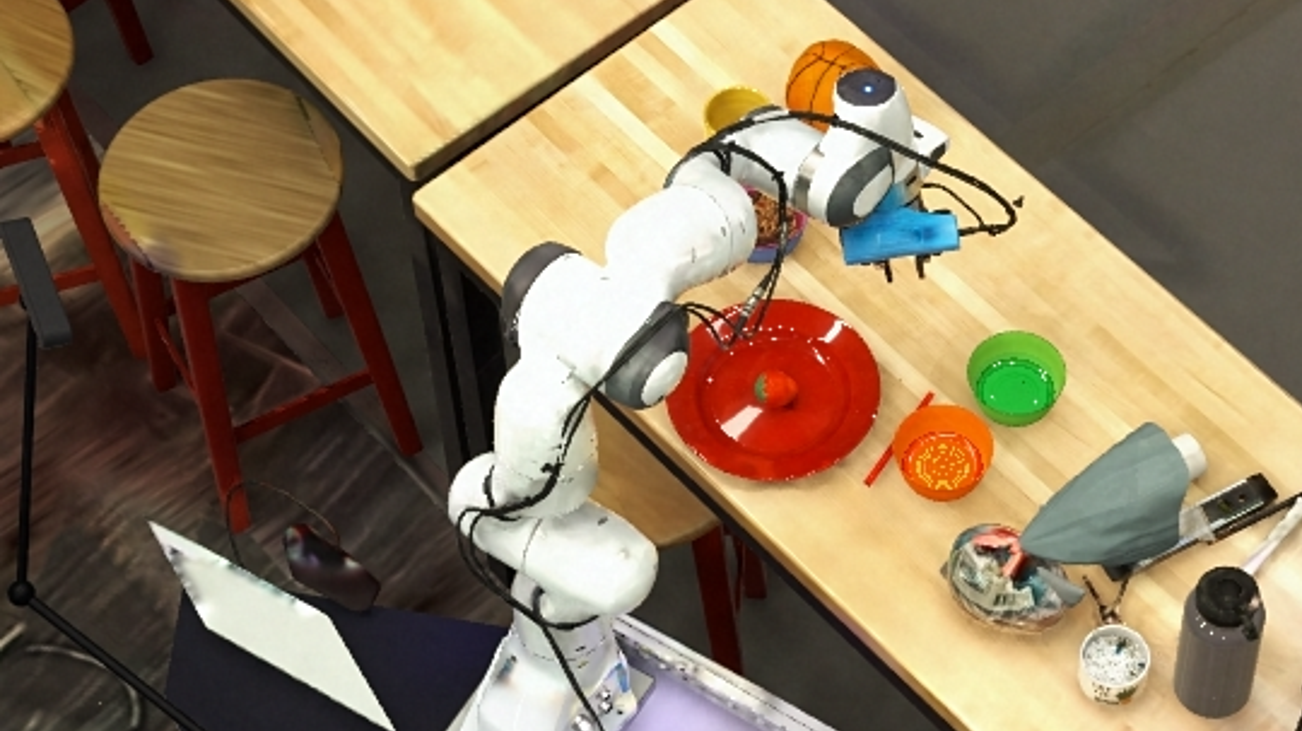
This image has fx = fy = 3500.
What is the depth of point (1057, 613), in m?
4.012
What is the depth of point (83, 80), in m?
5.660
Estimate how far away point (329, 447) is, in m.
5.291
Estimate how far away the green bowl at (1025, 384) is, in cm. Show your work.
Actual size ≈ 11.8 cm
Edges: (967, 378), (1065, 378)
Size in the image = 1065 - 967 = 98 px
Depth = focal length × actual size / size in the image = 3500 × 11.8 / 98 = 421.4 cm
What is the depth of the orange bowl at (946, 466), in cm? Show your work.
Actual size ≈ 11.7 cm
Edges: (895, 453), (992, 453)
Size in the image = 992 - 895 = 97 px
Depth = focal length × actual size / size in the image = 3500 × 11.7 / 97 = 422.2 cm
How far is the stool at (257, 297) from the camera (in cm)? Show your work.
Actual size ≈ 52.5 cm
Edges: (192, 84), (294, 418)
Size in the image = √((294 - 192)² + (418 - 84)²) = 349 px
Depth = focal length × actual size / size in the image = 3500 × 52.5 / 349 = 526.5 cm
